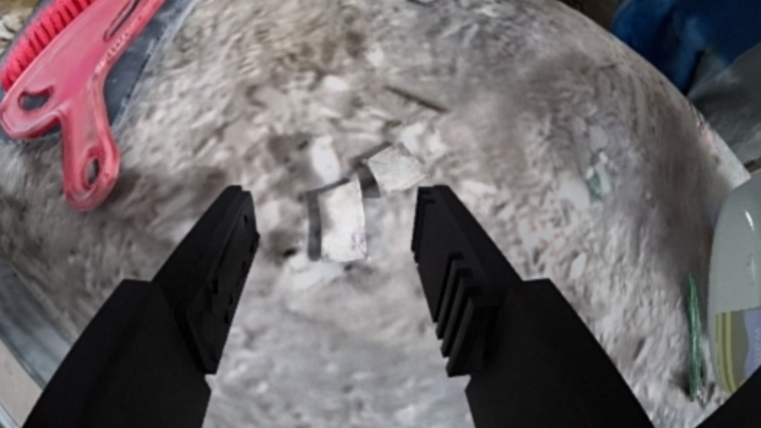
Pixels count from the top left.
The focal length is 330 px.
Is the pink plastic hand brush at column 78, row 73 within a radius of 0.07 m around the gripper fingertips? No.
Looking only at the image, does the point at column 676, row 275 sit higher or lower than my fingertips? Lower.
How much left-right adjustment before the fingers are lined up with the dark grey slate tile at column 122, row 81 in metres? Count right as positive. -0.117
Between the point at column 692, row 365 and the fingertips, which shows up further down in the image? The point at column 692, row 365.
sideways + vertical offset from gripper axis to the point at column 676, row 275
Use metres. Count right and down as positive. +0.206, +0.063
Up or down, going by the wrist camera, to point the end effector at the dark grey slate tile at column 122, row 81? up
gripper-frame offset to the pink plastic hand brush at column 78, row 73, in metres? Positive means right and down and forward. -0.149, -0.043, +0.090
